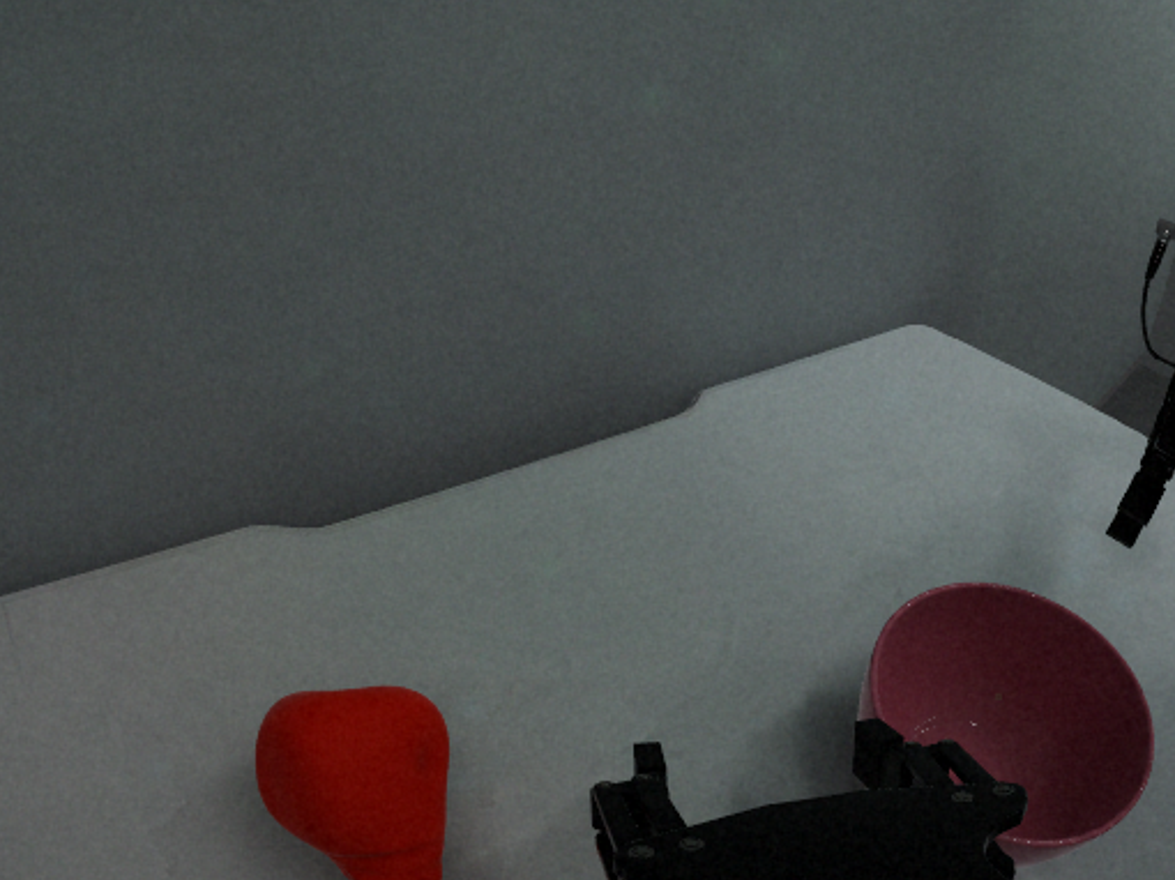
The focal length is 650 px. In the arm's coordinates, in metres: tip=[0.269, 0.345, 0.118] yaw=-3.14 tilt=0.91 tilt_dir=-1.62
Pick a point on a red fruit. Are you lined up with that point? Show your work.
Red fruit: pixel (309, 765)
Going straight down, the gripper lands at: (703, 873)
Offset right in the image ≈ -0.144 m
Offset up in the image ≈ 0.003 m
Image right, in the arm's axes = (cos(yaw), sin(yaw)) = (cos(-3.14), sin(-3.14)) = (-1.000, -0.002)
Image up, in the arm's axes = (-sin(yaw), cos(yaw)) = (0.002, -1.000)
Move = offset right × image right + offset up × image up = -0.144 × (-1.000, -0.002) + 0.003 × (0.002, -1.000) = (0.144, -0.003) m
Target = tip + move = (0.269, 0.345) + (0.144, -0.003) = (0.413, 0.342) m
Distance to move = √(0.144² + (-0.003)²) = 0.144 m
Lined up (within 0.02 m)? 0.144 ≥ 0.02, so no
